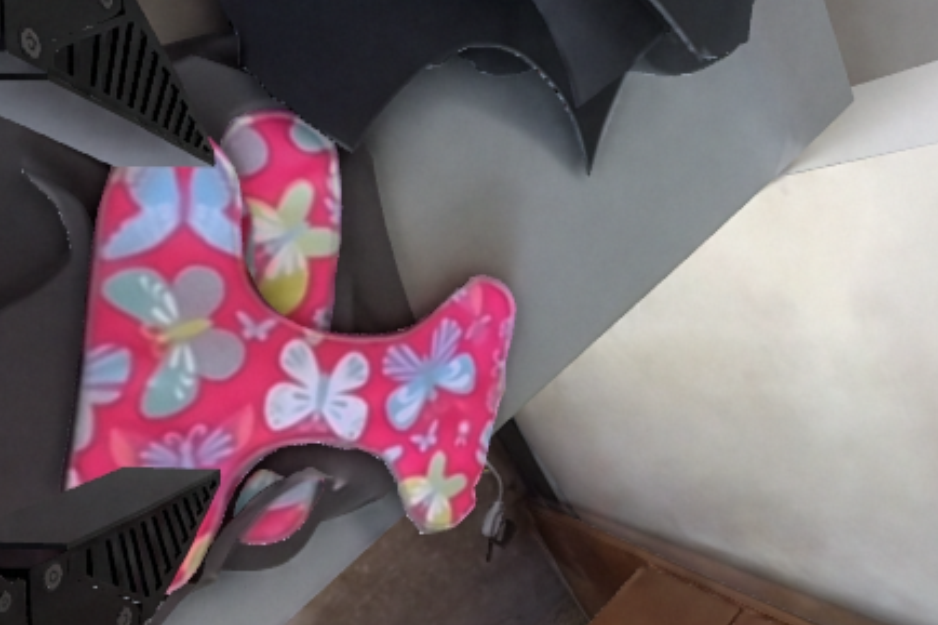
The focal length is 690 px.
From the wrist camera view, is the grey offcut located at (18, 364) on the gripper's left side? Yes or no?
yes
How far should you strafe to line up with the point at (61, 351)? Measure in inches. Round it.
left by 3
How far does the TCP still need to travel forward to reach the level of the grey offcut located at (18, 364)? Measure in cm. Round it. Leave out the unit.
4
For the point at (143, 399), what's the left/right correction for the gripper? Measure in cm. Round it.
left by 5
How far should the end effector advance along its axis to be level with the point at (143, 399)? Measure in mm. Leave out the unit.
61
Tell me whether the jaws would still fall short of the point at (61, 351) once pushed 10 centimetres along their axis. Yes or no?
no
